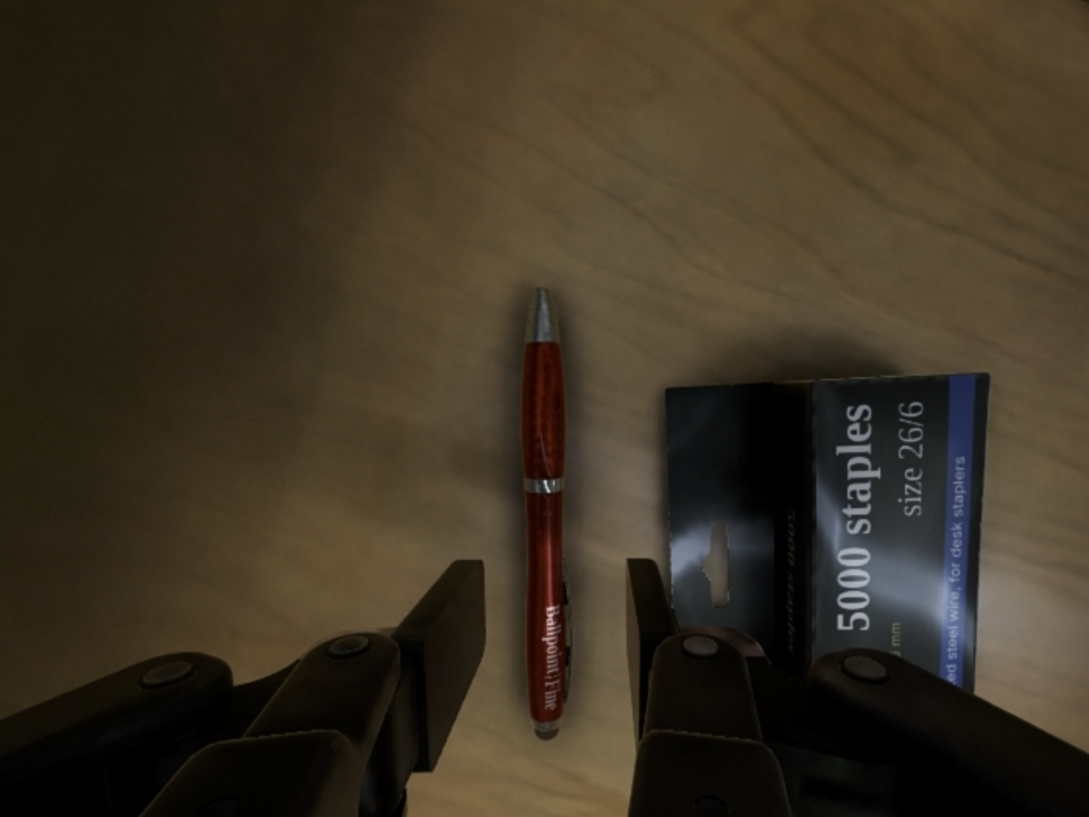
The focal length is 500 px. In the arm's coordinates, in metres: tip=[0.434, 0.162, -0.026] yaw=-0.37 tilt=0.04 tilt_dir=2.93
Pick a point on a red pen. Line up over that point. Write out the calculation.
Red pen: at (541, 465)
Spot straight below the gripper: (572, 543)
Gap right in the image ~ -0.008 m
Gap up in the image ~ 0.026 m
Image right, in the arm's axes = (cos(yaw), sin(yaw)) = (cos(-0.37), sin(-0.37)) = (0.932, -0.362)
Image up, in the arm's axes = (-sin(yaw), cos(yaw)) = (0.362, 0.932)
Move = gap right * image right + gap up * image up = -0.008 * (0.932, -0.362) + 0.026 * (0.362, 0.932) = (0.002, 0.027) m
Goal = tip + move = (0.434, 0.162) + (0.002, 0.027) = (0.436, 0.189) m
Distance to move = sqrt(0.002**2 + 0.027**2) = 0.027 m
Lined up before the move (within 0.02 m)? 0.027 >= 0.02, so no
